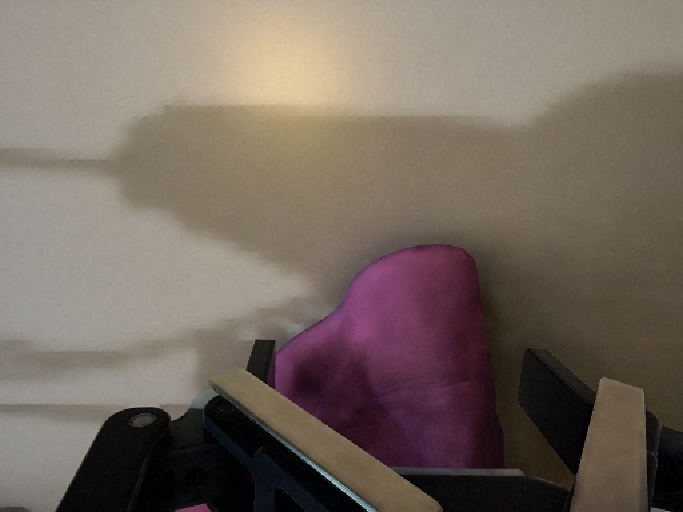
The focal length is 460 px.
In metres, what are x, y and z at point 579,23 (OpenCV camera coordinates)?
(0.078, -0.076, 0.150)

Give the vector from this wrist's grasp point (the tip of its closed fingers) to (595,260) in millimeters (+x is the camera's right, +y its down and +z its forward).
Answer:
(75, -34, 2)

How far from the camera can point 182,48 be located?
14.6cm

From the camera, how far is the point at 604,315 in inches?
7.01

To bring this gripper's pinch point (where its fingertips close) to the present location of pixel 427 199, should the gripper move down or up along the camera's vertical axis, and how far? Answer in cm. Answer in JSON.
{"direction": "up", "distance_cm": 5.6}

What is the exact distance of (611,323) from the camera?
0.587 feet

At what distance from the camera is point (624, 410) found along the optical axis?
102 millimetres

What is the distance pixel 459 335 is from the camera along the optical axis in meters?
0.139

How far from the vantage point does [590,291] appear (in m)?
0.175

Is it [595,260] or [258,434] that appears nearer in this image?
[258,434]

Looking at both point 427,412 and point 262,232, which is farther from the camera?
point 262,232

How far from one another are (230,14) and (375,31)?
0.046 metres

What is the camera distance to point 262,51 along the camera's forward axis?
147 millimetres

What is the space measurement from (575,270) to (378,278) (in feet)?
0.262

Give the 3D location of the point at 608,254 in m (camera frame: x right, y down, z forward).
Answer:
(0.100, -0.001, 0.172)

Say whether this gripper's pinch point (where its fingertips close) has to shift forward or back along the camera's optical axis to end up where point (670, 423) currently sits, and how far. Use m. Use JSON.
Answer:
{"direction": "forward", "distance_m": 0.022}

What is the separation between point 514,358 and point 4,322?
0.624ft

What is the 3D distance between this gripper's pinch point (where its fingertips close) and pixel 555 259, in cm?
6.9

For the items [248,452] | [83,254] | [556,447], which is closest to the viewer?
[248,452]

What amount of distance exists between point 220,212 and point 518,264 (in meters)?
0.110

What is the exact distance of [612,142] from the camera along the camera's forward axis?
161mm

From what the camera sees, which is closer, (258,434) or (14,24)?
(258,434)

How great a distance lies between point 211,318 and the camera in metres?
0.169

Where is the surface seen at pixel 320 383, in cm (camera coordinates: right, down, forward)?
(-0.7, 4.3, 15.4)

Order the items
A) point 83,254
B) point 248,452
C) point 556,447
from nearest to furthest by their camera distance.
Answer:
point 248,452 < point 556,447 < point 83,254

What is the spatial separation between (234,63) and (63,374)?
0.423 ft

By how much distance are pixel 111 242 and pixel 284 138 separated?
0.231 feet
